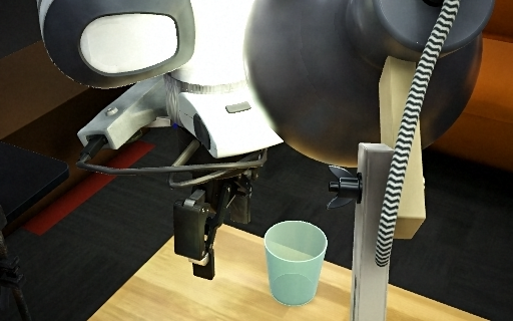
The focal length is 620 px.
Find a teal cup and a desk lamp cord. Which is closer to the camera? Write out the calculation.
Teal cup: at (295, 281), depth ≈ 73.2 cm
Desk lamp cord: at (404, 152), depth ≈ 24.3 cm
Compare the depths: 24.3 < 73.2
Closer: desk lamp cord
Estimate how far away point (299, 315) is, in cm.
75.2
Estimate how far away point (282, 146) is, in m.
2.43
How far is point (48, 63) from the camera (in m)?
2.27
